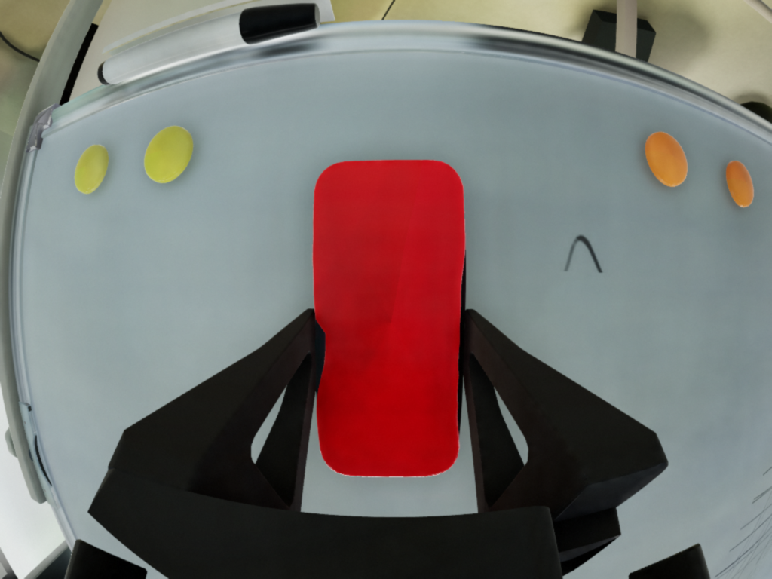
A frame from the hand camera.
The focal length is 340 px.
What's the along-axis gap between the gripper tips and the yellow magnet seen at 160,168? (in metres) -> About 0.044 m
In 3D, how far are the fingertips from the marker pen seen at 163,45? (in metres) -> About 0.167 m
Is the orange magnet seen at 671,170 to your left, gripper-wise? -> No
